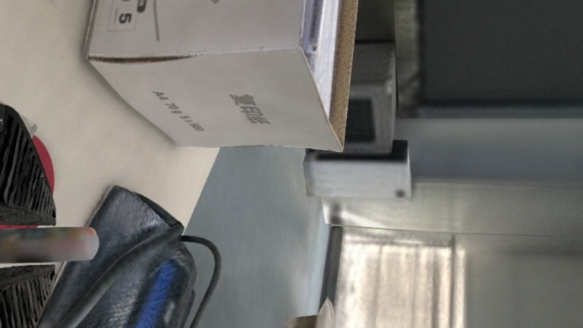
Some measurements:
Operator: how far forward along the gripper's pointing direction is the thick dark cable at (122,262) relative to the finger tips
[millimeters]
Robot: 386
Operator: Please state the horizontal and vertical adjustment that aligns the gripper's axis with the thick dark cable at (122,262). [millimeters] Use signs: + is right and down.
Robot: (-105, 21)
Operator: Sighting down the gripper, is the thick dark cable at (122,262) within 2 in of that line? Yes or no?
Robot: No
